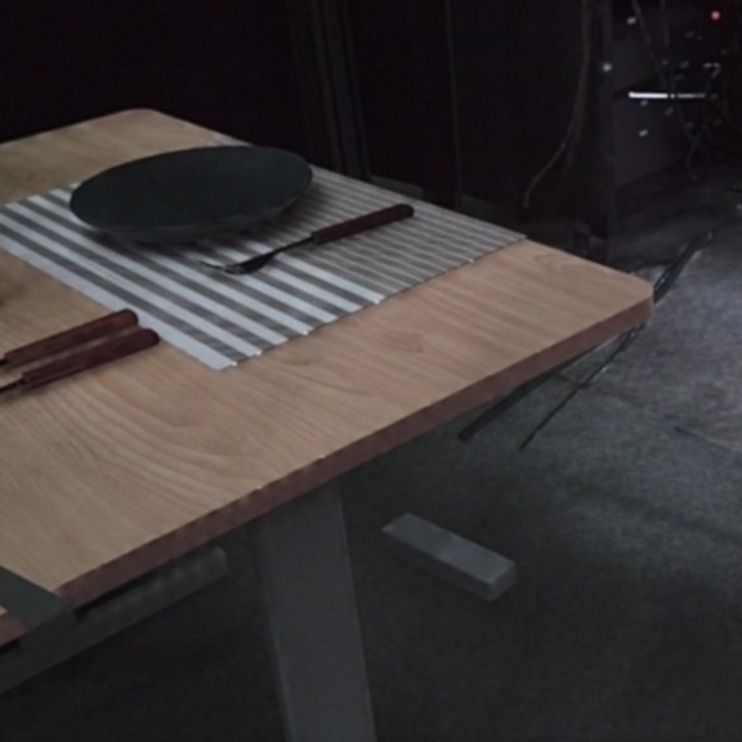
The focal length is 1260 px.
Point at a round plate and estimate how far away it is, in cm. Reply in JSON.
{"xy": [192, 182], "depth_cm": 118.7}
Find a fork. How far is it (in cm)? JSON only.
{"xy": [384, 215], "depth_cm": 107.0}
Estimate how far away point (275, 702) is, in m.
1.45
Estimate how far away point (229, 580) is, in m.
1.66
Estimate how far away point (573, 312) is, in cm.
90.6
